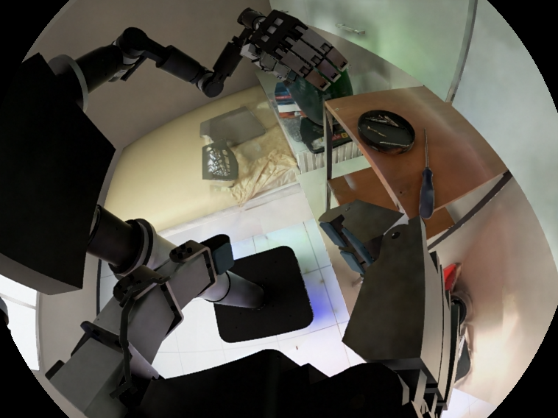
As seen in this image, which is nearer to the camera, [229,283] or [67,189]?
[67,189]

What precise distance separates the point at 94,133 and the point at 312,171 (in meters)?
1.09

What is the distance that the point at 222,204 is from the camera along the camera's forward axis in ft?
4.37

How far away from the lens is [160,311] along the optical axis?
0.310ft

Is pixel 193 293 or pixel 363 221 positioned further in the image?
pixel 193 293

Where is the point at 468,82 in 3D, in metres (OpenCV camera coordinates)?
(0.261, -0.175, 0.152)

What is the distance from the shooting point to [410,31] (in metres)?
0.20

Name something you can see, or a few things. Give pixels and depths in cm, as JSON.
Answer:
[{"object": "round black container", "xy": [404, 139], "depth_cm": 33.6}, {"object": "blue handled screwdriver", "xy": [429, 204], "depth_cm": 24.4}, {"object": "grey plastic chair", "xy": [234, 128], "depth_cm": 156.0}]

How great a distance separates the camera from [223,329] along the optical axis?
44.79 inches

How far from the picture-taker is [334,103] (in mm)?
427

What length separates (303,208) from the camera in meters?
1.63

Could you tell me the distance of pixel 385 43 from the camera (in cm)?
27.1

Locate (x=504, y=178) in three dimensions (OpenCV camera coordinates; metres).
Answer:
(0.548, -0.074, 0.269)

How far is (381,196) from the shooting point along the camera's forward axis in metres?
0.64

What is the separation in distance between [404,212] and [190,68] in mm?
671

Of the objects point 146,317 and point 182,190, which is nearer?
point 146,317

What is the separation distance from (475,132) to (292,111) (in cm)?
108.4

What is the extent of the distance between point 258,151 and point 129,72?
1.04 meters
